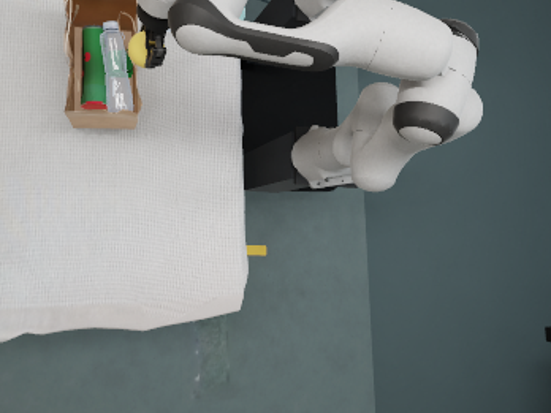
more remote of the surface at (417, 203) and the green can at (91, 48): the surface at (417, 203)
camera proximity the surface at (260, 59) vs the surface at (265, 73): the surface at (260, 59)
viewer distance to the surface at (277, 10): 1.61 meters
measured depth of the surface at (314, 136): 1.40 meters
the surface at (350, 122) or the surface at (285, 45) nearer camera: the surface at (285, 45)
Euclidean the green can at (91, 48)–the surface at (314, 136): 0.64 meters
